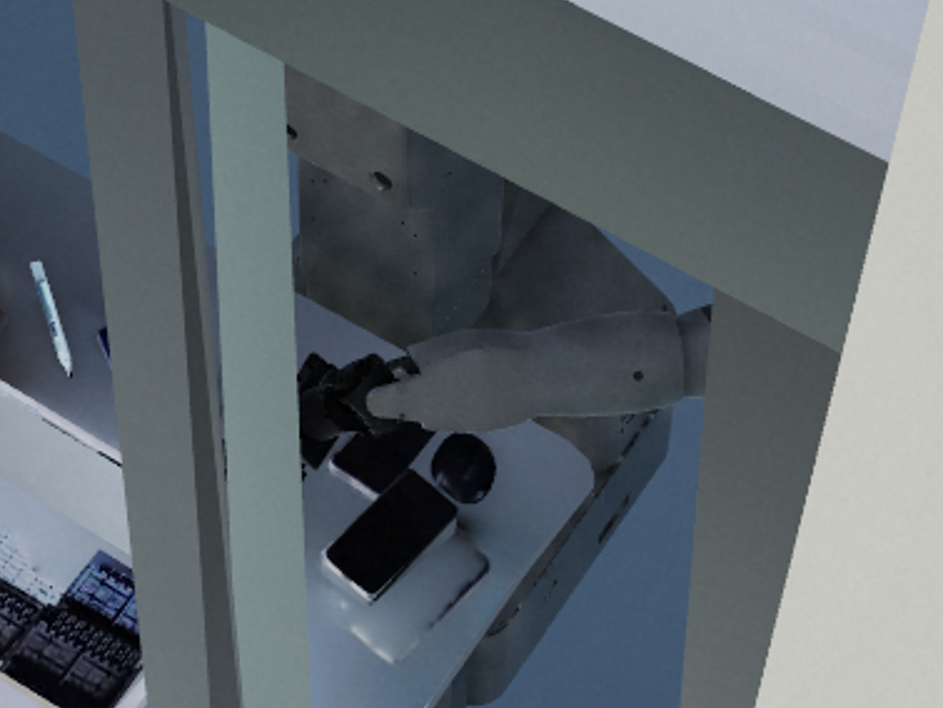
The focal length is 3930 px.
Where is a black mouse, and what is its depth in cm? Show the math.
Position in the image: (455, 462)
Edge pixels: (440, 443), (488, 491)
Size in pixels = sqrt((488 - 440)^2 + (491 - 443)^2) = 68 px
Real size ≈ 7.7 cm
Depth = focal length * real size / size in pixels = 3930 * 7.7 / 68 = 445.0 cm
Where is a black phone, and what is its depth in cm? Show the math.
Position in the image: (387, 552)
Edge pixels: (364, 508), (416, 560)
Size in pixels = sqrt((416 - 364)^2 + (560 - 508)^2) = 74 px
Real size ≈ 8.3 cm
Depth = focal length * real size / size in pixels = 3930 * 8.3 / 74 = 440.8 cm
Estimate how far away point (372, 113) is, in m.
4.071
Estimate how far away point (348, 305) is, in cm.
455.9
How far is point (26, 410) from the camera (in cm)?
423.7
